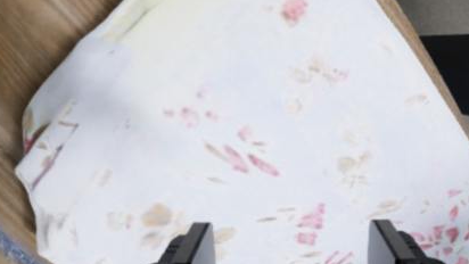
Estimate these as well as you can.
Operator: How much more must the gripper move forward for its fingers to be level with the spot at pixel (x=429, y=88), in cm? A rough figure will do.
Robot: 25 centimetres
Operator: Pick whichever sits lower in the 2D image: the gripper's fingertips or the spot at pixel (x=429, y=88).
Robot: the gripper's fingertips
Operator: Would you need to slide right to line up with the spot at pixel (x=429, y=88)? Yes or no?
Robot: yes
